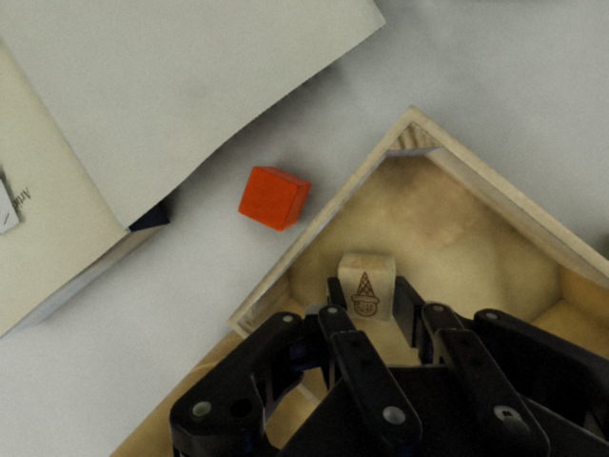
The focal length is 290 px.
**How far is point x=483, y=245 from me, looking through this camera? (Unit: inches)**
6.6 in

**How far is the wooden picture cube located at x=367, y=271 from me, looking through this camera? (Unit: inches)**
6.1 in

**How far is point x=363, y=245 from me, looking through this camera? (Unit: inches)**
7.2 in

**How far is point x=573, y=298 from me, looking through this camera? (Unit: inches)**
5.9 in

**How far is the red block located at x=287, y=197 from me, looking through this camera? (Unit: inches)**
6.5 in

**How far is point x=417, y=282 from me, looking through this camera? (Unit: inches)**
7.1 in

